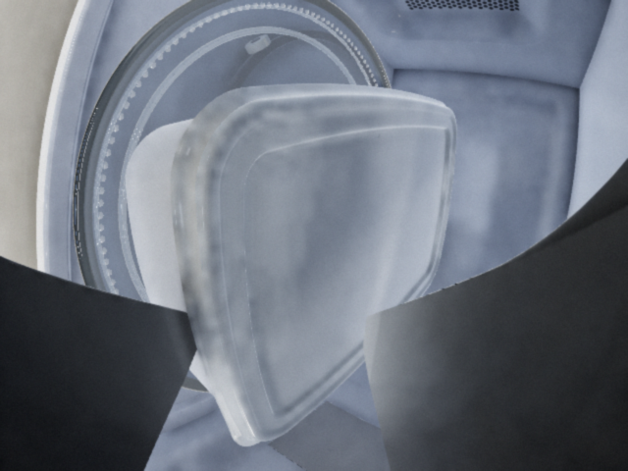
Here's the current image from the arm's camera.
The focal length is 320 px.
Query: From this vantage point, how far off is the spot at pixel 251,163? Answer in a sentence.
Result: Seen from the camera, the spot at pixel 251,163 lies at a depth of 2.8 inches.
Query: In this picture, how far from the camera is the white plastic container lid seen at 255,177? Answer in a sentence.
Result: The camera is separated from the white plastic container lid seen at 255,177 by 3.0 inches.
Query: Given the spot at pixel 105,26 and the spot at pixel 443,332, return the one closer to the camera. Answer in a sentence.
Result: Between the spot at pixel 443,332 and the spot at pixel 105,26, the nearer to the camera turns out to be the spot at pixel 443,332.
